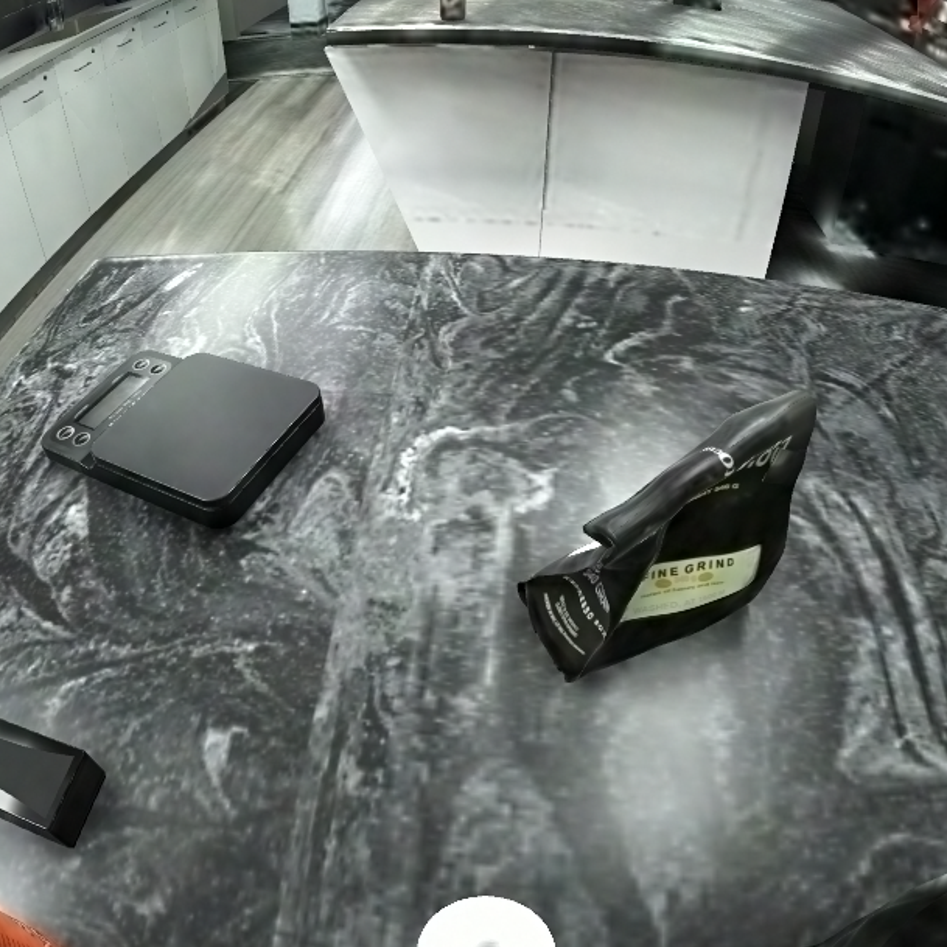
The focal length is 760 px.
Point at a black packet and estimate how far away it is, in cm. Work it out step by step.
Position in the image: (674, 555)
Edge pixels: (547, 652), (803, 461)
Size in pixels = sqrt((803 - 547)^2 + (652 - 461)^2) = 319 px
True size: about 16.6 cm
Depth = focal length * true size / size in pixels = 760 * 16.6 / 319 = 39.5 cm
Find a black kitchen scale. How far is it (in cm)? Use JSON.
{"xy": [204, 431], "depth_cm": 49.1}
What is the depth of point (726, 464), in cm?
31.1
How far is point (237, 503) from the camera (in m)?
0.463
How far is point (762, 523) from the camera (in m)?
0.367
